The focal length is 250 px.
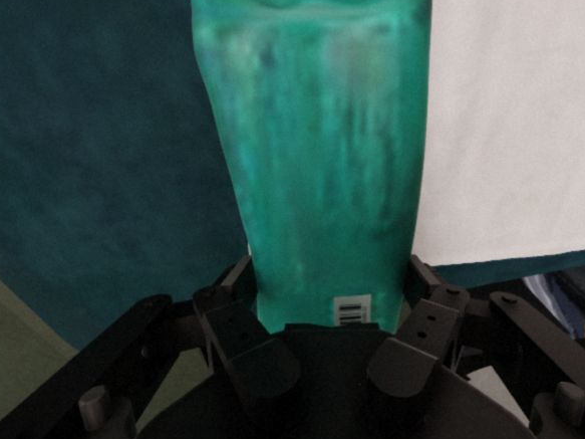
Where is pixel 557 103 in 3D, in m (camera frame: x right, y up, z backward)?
(0.167, 0.073, -0.133)

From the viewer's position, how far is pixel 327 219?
11.2 cm

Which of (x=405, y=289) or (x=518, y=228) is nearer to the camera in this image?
(x=405, y=289)

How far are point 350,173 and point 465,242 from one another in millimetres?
148

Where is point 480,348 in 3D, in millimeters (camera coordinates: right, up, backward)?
(72, -48, -87)

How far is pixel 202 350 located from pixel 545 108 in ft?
0.753

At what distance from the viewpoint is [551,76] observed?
128 mm

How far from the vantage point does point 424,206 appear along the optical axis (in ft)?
0.590

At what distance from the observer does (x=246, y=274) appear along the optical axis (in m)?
0.129

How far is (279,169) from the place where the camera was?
10.7cm

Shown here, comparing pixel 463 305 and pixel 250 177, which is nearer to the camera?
pixel 463 305

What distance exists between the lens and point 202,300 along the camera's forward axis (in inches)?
4.02

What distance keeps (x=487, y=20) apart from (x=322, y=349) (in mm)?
188

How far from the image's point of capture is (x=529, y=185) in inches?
6.19

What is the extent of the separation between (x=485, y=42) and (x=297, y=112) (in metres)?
0.129

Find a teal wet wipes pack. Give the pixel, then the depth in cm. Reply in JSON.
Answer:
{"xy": [347, 181], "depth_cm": 10.5}

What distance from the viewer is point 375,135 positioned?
97 mm

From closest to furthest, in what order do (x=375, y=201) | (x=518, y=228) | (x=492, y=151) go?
1. (x=375, y=201)
2. (x=492, y=151)
3. (x=518, y=228)
